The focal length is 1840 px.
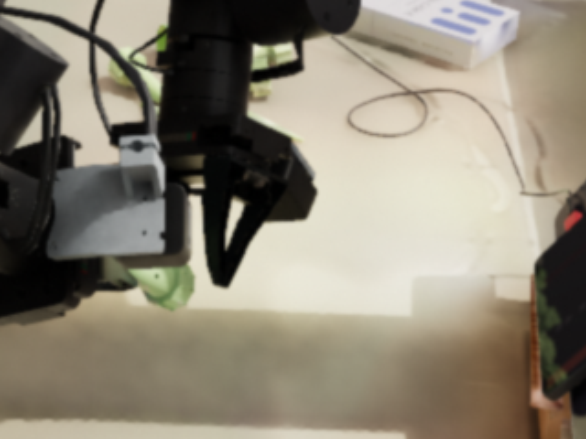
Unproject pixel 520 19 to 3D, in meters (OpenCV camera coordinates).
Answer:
(0.213, -0.188, 1.751)

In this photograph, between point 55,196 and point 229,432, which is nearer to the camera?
point 55,196

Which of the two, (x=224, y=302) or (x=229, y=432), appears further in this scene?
(x=224, y=302)

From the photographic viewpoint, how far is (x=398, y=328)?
130.3cm

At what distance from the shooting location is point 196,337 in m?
1.28

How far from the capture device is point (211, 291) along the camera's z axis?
52.31 inches

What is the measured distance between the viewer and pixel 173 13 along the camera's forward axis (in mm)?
1179

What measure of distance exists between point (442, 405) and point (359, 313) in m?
0.12

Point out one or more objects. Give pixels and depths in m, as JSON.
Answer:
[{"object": "white box", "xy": [425, 8], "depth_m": 1.695}]

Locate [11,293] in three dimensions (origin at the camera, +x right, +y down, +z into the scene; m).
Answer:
(-0.159, 0.042, 1.039)

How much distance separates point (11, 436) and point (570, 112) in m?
0.64

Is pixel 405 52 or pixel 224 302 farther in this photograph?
pixel 405 52

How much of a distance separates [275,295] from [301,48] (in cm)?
24.7

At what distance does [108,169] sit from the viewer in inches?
40.11

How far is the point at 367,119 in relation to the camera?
156.5 cm

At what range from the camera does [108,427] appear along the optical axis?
46.74 inches

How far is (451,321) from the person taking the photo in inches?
51.75

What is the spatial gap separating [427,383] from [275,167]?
18.1cm
